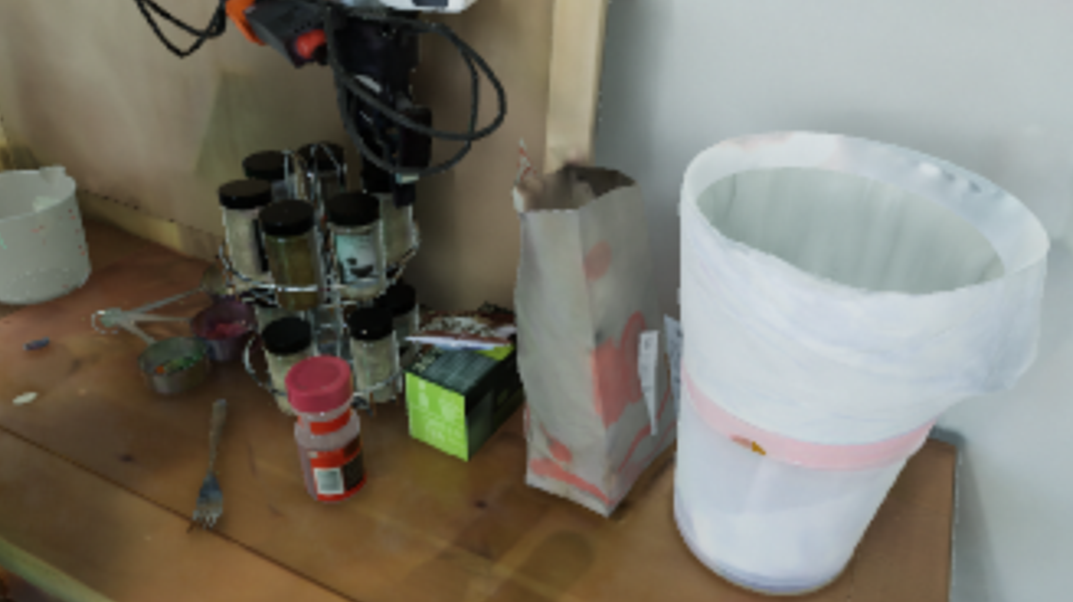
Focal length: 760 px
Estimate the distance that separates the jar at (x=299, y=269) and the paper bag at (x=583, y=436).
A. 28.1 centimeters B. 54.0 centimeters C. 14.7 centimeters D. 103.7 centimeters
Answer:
A
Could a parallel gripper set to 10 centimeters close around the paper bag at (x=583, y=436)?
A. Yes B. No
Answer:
B
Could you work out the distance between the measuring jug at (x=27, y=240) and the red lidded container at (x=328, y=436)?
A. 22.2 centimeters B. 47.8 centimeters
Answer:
B
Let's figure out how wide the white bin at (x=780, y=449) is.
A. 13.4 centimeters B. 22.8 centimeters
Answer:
B
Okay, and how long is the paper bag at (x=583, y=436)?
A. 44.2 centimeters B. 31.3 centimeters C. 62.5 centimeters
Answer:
B
